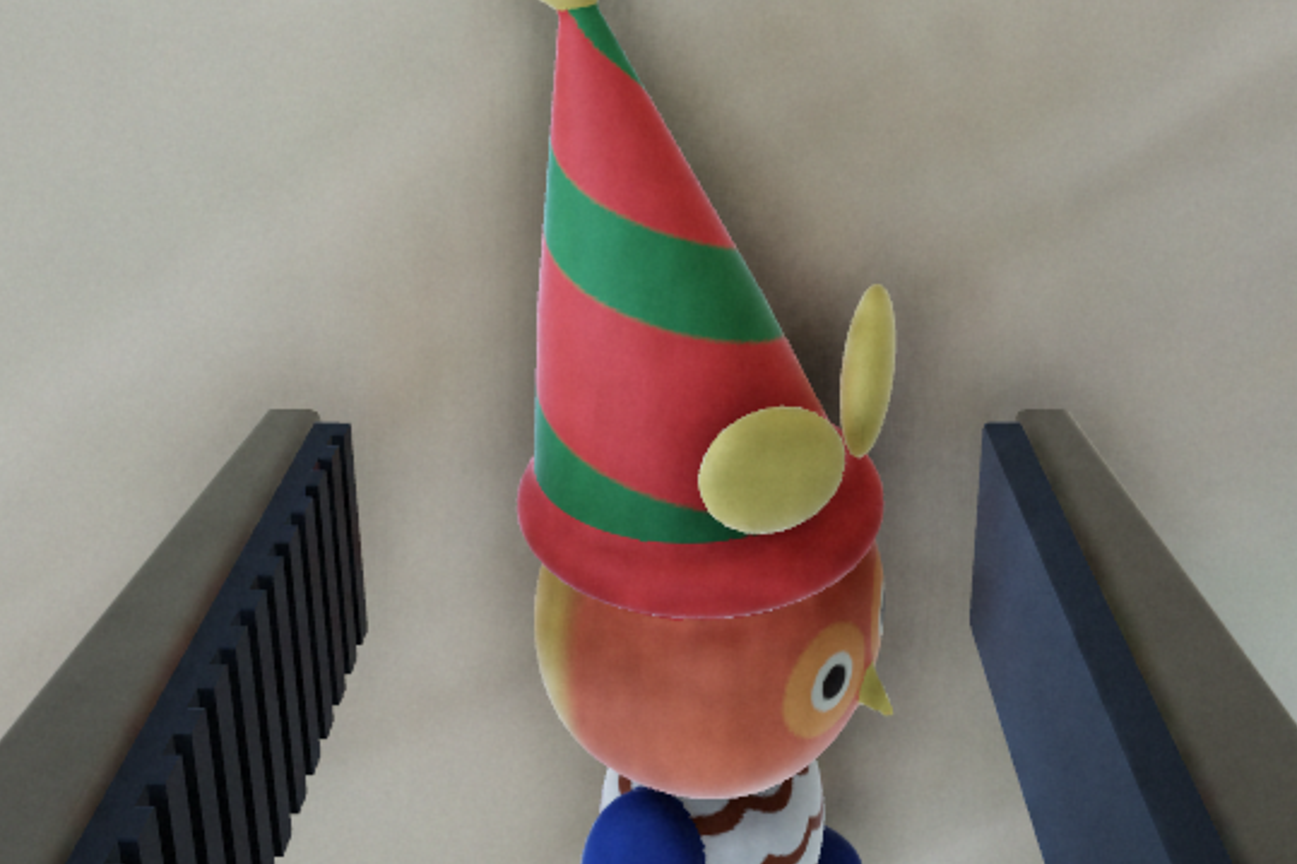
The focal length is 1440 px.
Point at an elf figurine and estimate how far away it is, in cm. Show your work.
Pixel: (672, 624)
Edges: (517, 500), (883, 501)
Size in pixels = √((883 − 517)² + (501 − 500)²) = 366 px
Real size ≈ 3.1 cm
Depth = focal length × real size ÷ size in pixels = 1440 × 3.1 ÷ 366 = 12.2 cm
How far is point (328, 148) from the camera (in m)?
0.132
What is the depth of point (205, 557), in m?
0.099
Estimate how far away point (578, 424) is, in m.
0.114
